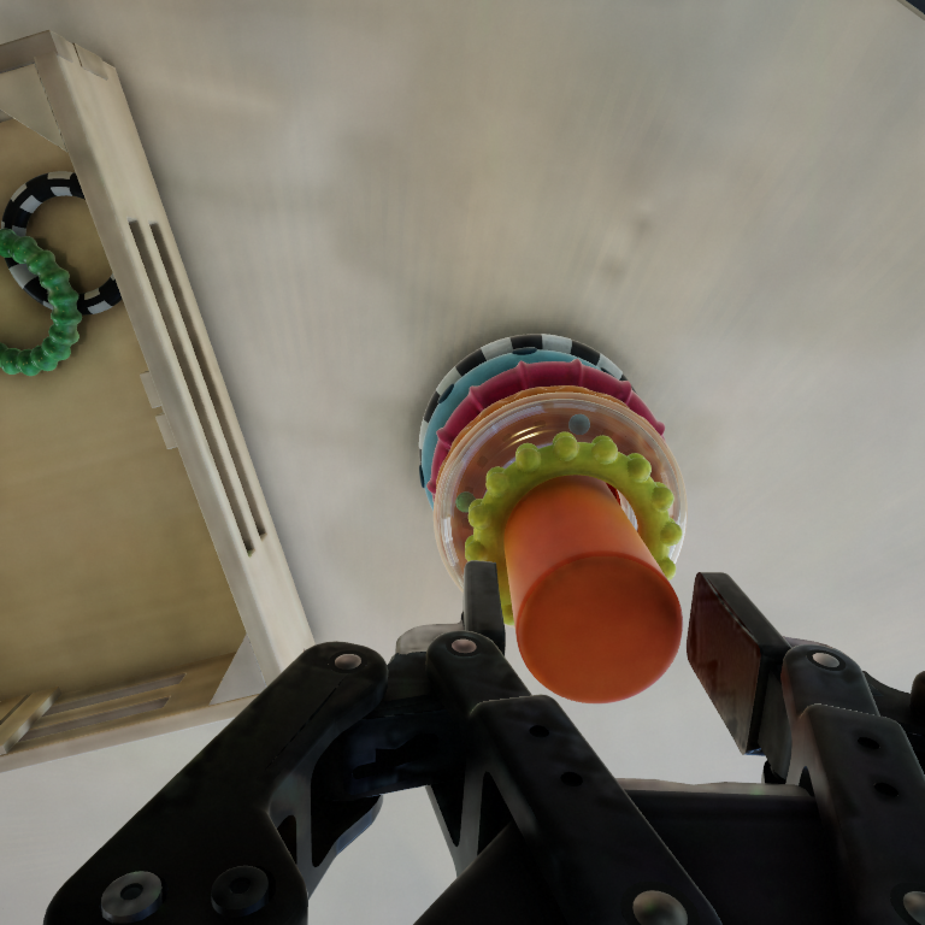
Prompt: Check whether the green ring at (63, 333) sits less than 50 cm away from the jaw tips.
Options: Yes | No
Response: Yes

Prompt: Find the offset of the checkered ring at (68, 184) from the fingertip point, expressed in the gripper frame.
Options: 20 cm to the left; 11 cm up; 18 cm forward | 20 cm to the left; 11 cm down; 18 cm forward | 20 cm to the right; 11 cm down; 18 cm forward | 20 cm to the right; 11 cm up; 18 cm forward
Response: 20 cm to the left; 11 cm up; 18 cm forward

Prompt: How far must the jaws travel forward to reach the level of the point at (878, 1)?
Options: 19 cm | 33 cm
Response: 19 cm

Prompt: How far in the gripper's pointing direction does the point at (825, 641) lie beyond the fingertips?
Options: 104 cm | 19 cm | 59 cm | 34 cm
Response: 19 cm

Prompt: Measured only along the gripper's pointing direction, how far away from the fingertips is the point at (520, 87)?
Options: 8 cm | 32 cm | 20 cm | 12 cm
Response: 20 cm

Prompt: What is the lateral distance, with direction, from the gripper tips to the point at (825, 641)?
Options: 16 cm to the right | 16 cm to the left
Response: 16 cm to the right

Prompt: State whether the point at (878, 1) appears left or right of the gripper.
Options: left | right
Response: right

